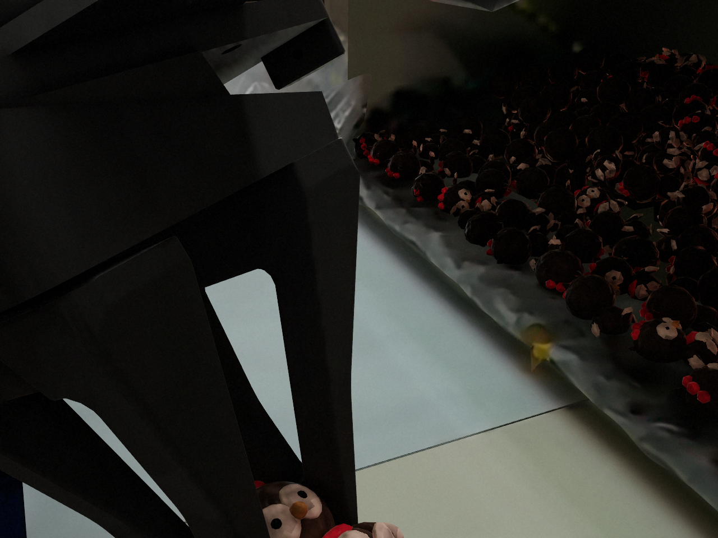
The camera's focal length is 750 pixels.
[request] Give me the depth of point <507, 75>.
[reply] 59.3 centimeters
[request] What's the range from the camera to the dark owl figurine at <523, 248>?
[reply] 40.5 centimeters
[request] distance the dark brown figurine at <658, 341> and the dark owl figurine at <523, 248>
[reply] 10.0 centimeters
